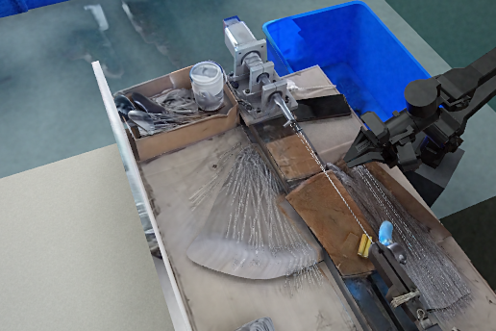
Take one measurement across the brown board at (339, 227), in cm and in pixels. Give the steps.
Real size ≈ 23.7 cm
Edges: (306, 179), (370, 271)
Apparent size = √((370 − 306)² + (271 − 179)²) = 112 px
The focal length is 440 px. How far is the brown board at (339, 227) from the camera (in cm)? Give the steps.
Distance = focal length × real size ÷ apparent size = 440 × 23.7 ÷ 112 = 93.1 cm
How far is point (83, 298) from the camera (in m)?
0.926
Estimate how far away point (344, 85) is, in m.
1.847
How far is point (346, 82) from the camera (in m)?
1.857
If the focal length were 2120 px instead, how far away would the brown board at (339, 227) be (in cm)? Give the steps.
Distance = focal length × real size ÷ apparent size = 2120 × 23.7 ÷ 112 = 448.6 cm
